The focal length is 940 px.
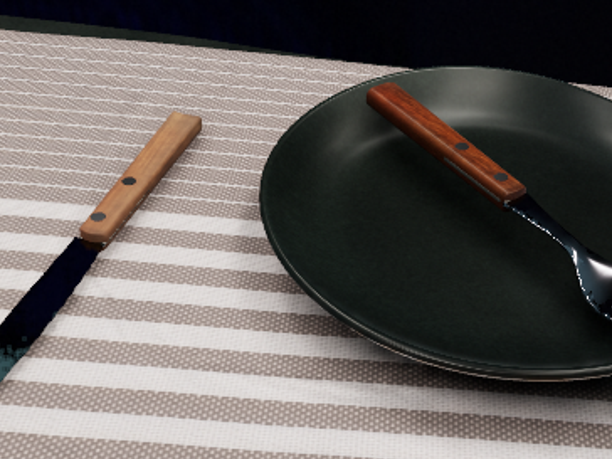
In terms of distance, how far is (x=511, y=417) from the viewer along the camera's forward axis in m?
0.34

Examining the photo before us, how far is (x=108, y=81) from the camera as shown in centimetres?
51.6

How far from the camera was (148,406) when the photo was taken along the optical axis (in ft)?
1.12

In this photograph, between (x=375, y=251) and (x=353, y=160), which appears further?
(x=353, y=160)

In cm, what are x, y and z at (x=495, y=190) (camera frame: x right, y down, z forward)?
(8.0, -1.6, 39.0)

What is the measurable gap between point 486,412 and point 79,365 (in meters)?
0.15

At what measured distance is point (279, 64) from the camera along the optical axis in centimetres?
53.4

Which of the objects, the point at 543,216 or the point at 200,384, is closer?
the point at 200,384

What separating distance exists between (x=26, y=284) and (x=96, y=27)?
153.5 centimetres

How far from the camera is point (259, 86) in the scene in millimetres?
515

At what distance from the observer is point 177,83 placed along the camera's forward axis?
51.6 centimetres

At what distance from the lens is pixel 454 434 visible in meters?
0.33

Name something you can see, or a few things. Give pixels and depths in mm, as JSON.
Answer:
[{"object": "fork", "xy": [443, 140], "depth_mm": 414}]

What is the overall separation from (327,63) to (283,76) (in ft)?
0.10

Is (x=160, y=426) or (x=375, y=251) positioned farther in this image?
(x=375, y=251)

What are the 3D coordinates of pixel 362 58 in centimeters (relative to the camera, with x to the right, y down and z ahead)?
(8.6, -26.3, 143.2)

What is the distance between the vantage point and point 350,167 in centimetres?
43.8

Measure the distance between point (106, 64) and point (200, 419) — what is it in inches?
10.15
